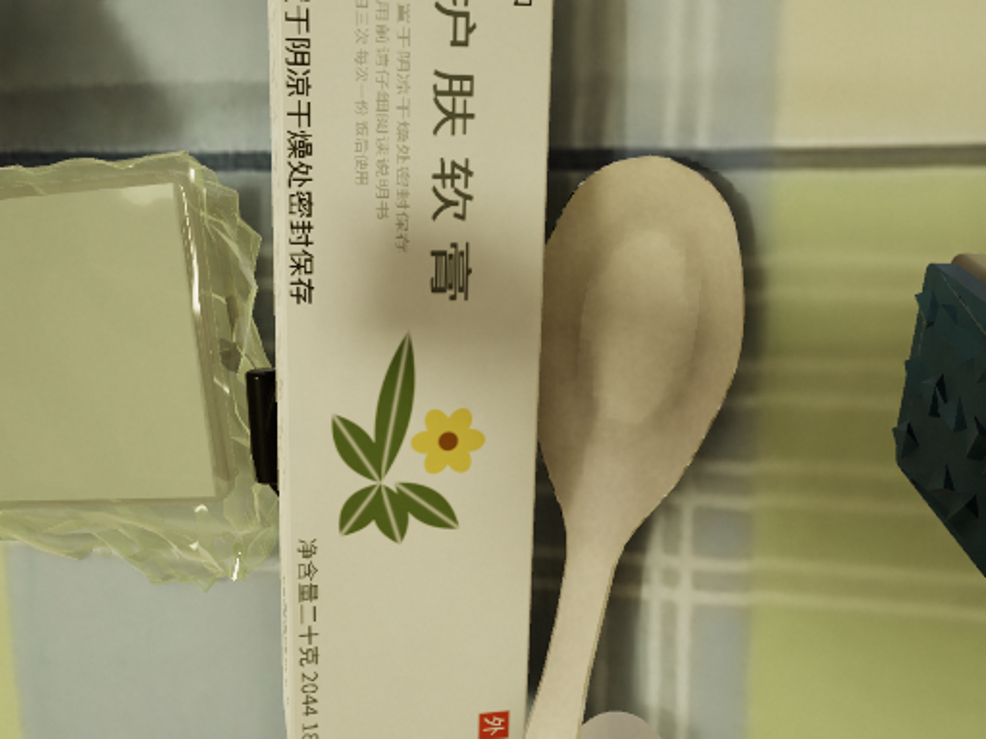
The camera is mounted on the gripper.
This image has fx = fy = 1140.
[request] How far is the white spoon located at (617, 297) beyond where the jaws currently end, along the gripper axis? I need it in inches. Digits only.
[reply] 3.5
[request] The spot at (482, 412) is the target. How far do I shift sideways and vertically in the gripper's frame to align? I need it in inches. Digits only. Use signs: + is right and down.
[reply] +0.2, +1.3
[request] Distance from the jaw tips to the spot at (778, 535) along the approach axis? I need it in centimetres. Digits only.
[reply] 7.8
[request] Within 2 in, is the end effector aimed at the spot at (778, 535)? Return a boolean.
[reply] false
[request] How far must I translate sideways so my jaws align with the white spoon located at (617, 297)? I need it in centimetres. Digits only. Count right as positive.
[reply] +2.7
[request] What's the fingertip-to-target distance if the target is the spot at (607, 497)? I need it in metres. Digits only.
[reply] 0.098
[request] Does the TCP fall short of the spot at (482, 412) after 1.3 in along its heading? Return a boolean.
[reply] true
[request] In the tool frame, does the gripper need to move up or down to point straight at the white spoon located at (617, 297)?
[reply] down
